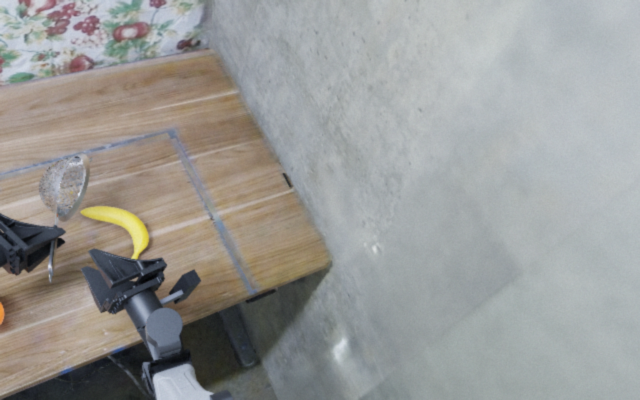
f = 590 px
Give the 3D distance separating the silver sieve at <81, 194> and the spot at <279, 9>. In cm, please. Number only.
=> 59
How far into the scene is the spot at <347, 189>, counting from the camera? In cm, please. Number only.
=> 129
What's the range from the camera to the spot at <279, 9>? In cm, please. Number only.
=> 133
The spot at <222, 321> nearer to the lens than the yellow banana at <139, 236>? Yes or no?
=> no
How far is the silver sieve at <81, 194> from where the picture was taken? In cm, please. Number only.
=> 120
